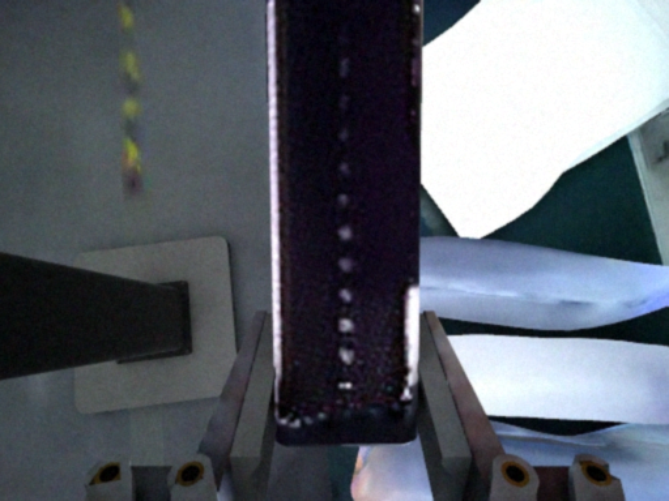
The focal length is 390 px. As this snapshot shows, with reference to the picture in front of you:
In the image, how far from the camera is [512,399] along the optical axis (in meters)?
0.210

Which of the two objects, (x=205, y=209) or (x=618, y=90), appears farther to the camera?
(x=205, y=209)

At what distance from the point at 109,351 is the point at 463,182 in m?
0.659

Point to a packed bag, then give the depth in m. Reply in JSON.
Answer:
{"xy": [485, 295], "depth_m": 0.236}

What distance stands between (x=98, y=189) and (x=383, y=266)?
4.107 ft

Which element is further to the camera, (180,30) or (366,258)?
(180,30)

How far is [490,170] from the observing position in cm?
32.3

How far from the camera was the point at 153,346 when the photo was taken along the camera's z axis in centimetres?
85.1

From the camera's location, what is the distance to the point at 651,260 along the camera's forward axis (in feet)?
1.062

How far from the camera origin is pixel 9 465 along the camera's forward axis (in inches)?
39.78

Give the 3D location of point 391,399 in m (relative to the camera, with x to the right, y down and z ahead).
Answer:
(0.018, 0.048, 0.127)

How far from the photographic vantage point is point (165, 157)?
45.69 inches

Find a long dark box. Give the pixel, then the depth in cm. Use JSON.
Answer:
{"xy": [326, 257], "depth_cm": 12.3}

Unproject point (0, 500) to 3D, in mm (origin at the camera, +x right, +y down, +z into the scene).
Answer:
(-845, 633, 996)

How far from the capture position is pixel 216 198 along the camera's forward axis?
3.726 ft

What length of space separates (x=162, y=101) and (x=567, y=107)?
1170 millimetres

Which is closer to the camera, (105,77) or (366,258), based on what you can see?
(366,258)

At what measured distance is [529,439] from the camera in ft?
0.815

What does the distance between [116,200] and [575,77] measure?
1157 millimetres
